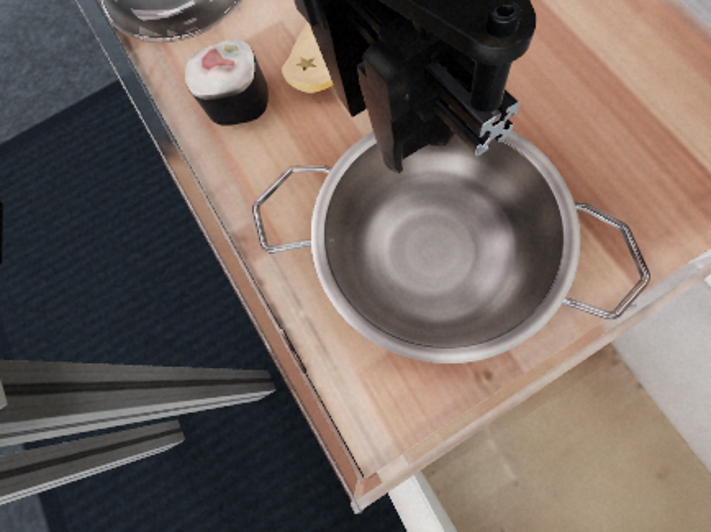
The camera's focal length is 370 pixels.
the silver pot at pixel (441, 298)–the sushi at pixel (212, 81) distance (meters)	0.141
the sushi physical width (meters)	0.033
